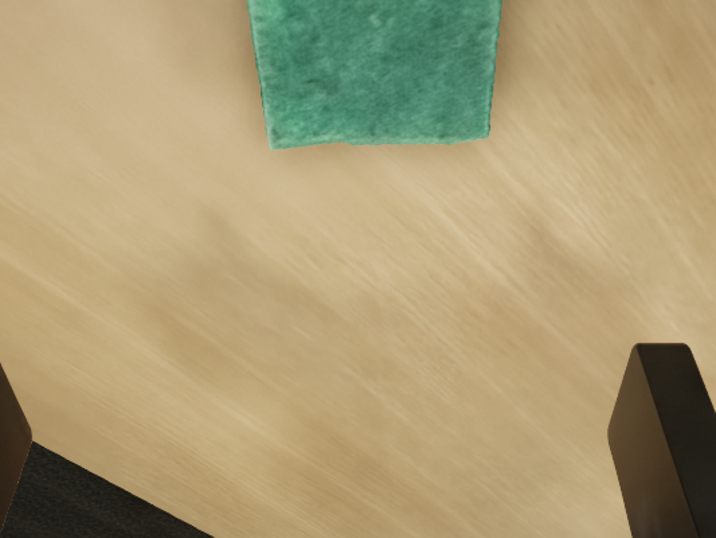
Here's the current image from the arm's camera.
The z-distance from the camera to the surface at [610, 462] is 0.341 m.
Of the surface at [15, 89] and the surface at [417, 8], the shallower in depth is the surface at [417, 8].
The z-distance from the camera to the surface at [396, 253] is 0.266 m.
A string stretched from the surface at [280, 413] to the surface at [396, 253] would measure 0.099 m.
The estimated distance from the surface at [417, 8] to the surface at [320, 219] is 0.085 m.
